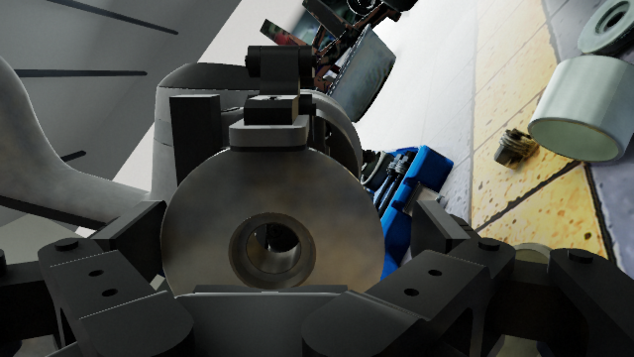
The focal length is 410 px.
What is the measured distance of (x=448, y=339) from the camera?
8.1cm

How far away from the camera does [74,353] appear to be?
0.062m

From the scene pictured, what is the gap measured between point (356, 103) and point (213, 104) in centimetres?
144.7

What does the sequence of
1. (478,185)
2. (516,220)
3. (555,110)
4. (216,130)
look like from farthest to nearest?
(478,185)
(516,220)
(555,110)
(216,130)

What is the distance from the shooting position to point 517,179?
44.8 cm

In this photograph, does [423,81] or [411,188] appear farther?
[423,81]

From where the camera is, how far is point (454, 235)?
10.8 centimetres

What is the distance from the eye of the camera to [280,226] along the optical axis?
0.187 metres

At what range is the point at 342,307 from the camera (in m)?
0.059

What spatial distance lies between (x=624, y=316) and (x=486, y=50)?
2.535 ft

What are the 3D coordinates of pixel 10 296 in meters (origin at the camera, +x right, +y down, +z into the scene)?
(-0.068, 0.026, 0.091)

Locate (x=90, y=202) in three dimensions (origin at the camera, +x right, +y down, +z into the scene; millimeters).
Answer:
(-199, 21, 360)

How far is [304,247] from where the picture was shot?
141 millimetres

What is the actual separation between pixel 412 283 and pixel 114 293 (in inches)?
2.00

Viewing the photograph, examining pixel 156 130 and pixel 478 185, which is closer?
pixel 156 130

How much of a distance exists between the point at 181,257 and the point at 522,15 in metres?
0.728

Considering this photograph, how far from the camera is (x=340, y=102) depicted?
5.458ft

